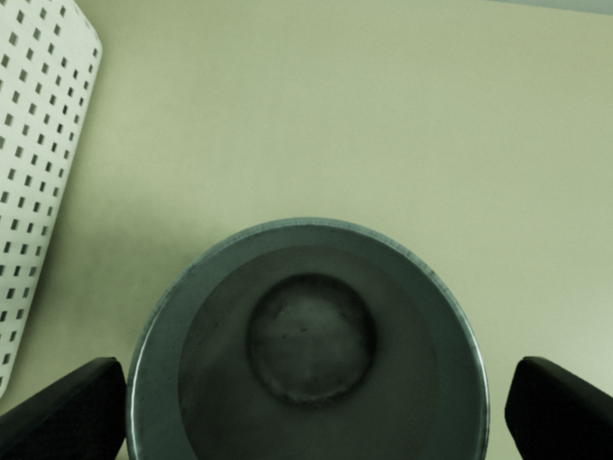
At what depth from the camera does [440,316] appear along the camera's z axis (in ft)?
0.244

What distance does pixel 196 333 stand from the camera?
89mm

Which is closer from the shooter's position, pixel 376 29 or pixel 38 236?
pixel 38 236

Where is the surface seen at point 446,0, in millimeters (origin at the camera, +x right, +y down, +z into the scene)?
(79, -129, 175)

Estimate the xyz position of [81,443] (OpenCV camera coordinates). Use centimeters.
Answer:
(-4.7, 4.5, 6.6)

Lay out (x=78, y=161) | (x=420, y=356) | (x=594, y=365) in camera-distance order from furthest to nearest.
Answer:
1. (x=78, y=161)
2. (x=594, y=365)
3. (x=420, y=356)

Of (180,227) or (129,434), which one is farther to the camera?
(180,227)

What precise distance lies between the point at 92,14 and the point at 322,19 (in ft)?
0.422

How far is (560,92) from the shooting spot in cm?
16.3

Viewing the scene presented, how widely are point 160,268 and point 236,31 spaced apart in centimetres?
13.4

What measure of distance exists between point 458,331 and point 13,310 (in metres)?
0.175

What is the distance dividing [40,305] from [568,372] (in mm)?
201

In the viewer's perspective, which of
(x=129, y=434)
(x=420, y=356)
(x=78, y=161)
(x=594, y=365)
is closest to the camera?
(x=129, y=434)

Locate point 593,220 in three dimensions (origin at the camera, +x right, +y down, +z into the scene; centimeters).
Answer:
(14.2, -0.5, 15.0)

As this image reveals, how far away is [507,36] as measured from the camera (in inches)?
6.70

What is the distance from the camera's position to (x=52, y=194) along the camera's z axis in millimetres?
150

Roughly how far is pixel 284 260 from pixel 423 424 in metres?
0.060

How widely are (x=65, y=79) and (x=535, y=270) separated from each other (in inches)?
9.43

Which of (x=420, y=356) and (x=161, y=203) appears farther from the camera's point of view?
(x=161, y=203)

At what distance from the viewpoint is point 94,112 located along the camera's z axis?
0.168 meters

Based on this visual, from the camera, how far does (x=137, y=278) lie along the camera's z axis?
15.1 cm

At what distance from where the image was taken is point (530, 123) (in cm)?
16.0

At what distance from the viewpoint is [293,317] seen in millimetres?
144
